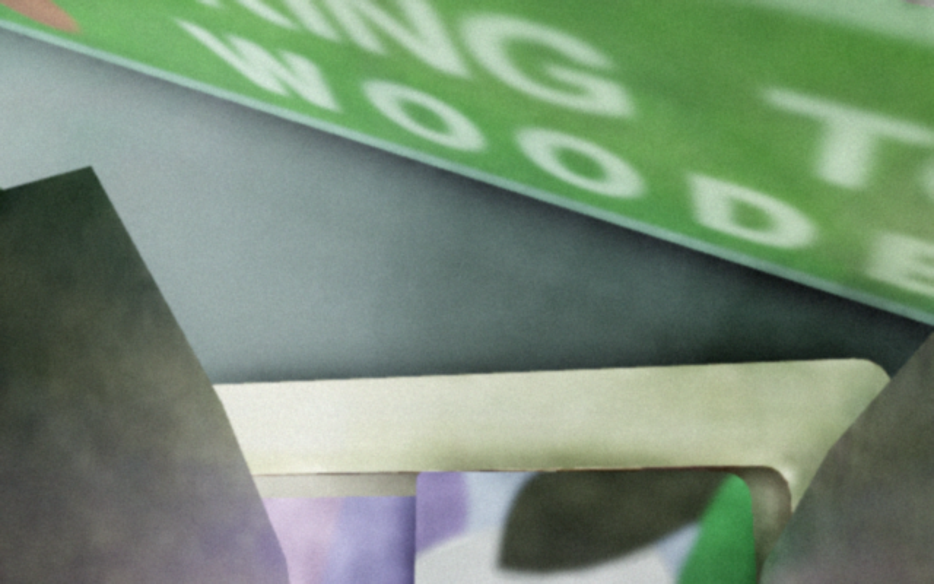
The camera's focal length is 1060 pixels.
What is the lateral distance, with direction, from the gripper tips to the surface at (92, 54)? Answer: Left 49 mm
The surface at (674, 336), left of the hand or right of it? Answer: Right
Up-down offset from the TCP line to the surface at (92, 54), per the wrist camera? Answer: Up 40 mm
